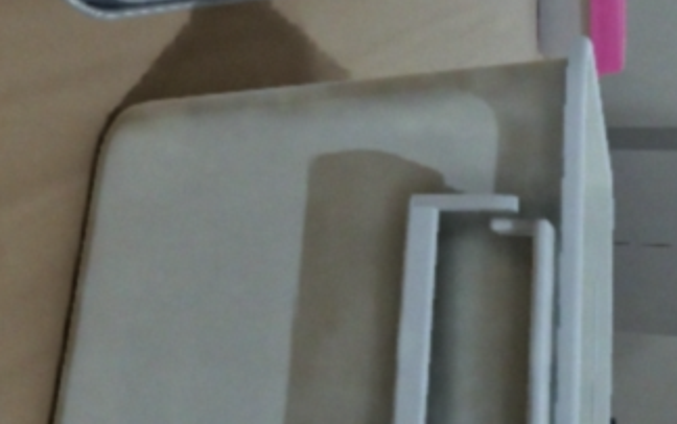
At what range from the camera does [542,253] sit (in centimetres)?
15.1

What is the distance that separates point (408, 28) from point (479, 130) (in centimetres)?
36.8

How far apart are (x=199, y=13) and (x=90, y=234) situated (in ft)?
0.329

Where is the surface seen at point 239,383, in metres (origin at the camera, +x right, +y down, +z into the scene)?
(-0.024, 0.042, 0.193)

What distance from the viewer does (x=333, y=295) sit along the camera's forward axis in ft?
0.607

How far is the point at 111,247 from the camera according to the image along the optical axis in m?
0.217

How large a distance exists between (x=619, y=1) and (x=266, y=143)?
1.065m

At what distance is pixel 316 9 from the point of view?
1.226 feet

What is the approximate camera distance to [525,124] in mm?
170

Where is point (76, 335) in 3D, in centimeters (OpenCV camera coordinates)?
(-7.4, 3.4, 21.8)

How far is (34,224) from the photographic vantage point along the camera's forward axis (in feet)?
0.686

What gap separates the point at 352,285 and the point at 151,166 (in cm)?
7.3

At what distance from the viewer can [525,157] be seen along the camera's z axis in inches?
6.64

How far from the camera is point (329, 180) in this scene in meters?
0.190

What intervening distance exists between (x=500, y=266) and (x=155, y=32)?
0.150 m

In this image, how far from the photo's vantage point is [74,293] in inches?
8.88

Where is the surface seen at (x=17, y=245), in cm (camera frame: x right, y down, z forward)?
(-8.5, 0.8, 20.4)
